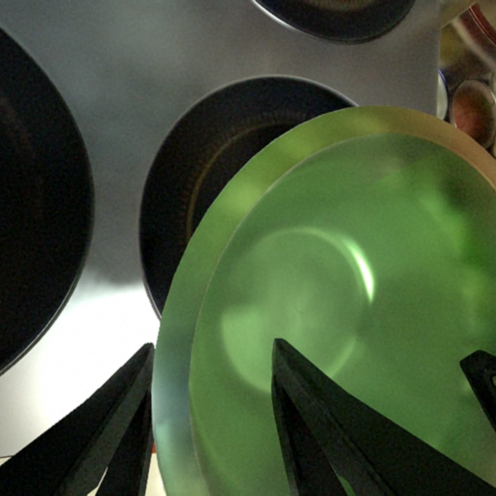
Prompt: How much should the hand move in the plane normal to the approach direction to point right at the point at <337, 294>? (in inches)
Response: Move the gripper 3.8 in right and 1.3 in down.

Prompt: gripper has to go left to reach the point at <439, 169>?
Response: no

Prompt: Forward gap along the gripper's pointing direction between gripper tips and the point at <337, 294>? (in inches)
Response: Roughly 3.4 in ahead of the tips.

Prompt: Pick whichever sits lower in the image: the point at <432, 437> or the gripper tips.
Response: The point at <432, 437> is lower in the image.

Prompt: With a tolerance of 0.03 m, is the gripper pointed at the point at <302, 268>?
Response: no

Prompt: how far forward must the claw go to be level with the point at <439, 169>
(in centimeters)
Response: About 5.5 cm along the axis.

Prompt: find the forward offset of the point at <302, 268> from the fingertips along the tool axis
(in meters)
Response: Still 0.088 m.

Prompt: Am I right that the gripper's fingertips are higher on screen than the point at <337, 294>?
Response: No.

